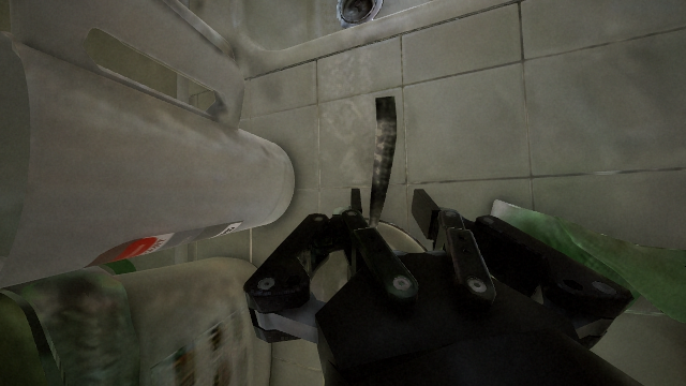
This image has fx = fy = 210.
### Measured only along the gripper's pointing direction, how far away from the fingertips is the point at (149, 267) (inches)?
3.0

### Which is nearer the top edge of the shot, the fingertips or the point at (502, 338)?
the fingertips

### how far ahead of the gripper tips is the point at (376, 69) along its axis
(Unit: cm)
13.3

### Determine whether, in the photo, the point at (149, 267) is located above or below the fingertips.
below

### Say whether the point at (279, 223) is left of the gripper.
yes

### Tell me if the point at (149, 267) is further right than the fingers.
no

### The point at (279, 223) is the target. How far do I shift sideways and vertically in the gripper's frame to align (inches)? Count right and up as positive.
-4.8, -3.2

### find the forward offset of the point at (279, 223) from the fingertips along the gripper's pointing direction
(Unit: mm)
89

